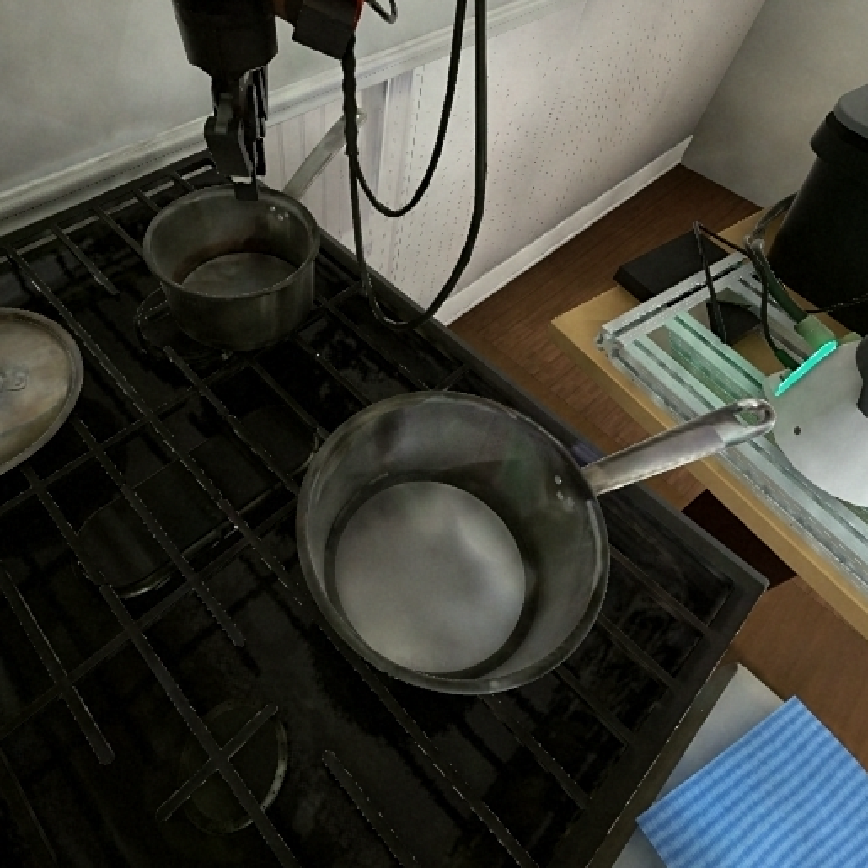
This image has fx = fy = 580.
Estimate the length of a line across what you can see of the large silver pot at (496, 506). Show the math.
Actual span ≈ 16.2 cm
Edge pixels: (531, 680), (537, 423)
Span in the image = √((537 - 531)² + (680 - 423)²) = 257 px
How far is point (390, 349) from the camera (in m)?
0.63
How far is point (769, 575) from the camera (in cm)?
70.4
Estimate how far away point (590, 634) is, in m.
0.48
